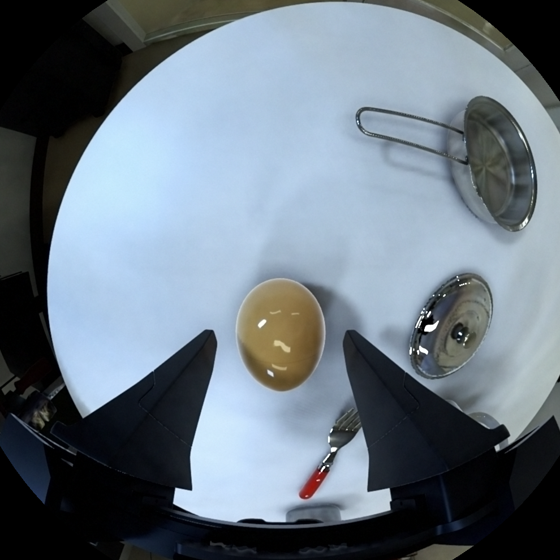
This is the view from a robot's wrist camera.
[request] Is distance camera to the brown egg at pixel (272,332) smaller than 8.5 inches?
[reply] yes
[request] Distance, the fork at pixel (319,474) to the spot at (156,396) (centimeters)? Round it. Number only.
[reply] 22
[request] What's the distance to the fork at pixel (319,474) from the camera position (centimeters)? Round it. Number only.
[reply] 17
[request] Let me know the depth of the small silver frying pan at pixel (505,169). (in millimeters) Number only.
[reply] 106
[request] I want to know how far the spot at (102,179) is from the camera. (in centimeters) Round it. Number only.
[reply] 11
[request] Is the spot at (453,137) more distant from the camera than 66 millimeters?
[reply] yes
